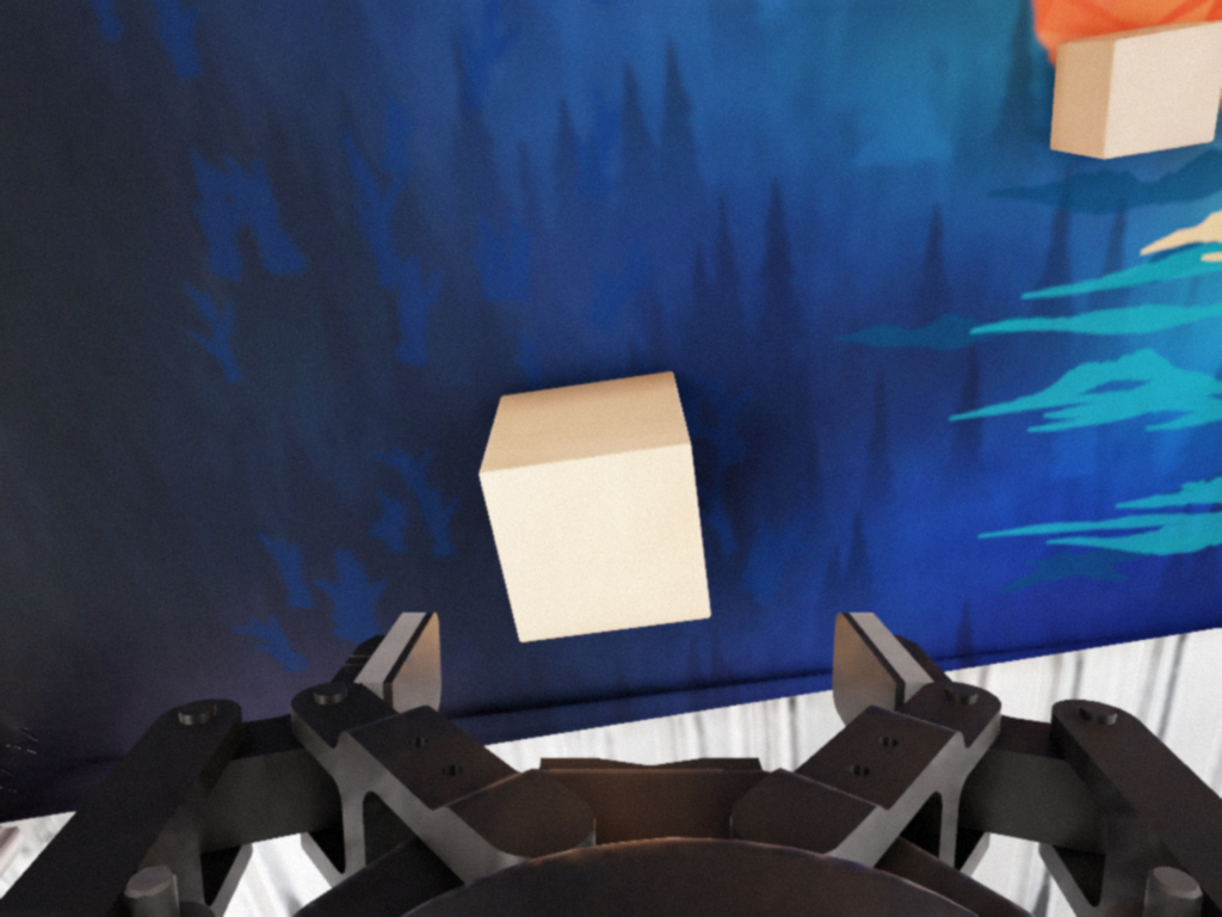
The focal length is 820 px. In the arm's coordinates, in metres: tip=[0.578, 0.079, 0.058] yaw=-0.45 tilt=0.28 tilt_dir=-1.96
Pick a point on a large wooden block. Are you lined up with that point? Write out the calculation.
Large wooden block: at (606, 523)
Spot straight below the gripper: (626, 515)
Error right in the picture ≈ -0.006 m
Error up in the picture ≈ -0.003 m
Picture right, in the arm's axes = (cos(yaw), sin(yaw)) = (cos(-0.45), sin(-0.45)) = (0.900, -0.435)
Picture up, in the arm's axes = (-sin(yaw), cos(yaw)) = (0.435, 0.900)
Move = error right × picture right + error up × picture up = -0.006 × (0.900, -0.435) + (-0.003) × (0.435, 0.900) = (-0.007, 0.000) m
New position = tip + move = (0.578, 0.079) + (-0.007, 0.000) = (0.571, 0.079) m
Distance to move = √((-0.007)² + 0.000²) = 0.007 m
Lined up (within 0.02 m)? 0.007 < 0.02, so yes
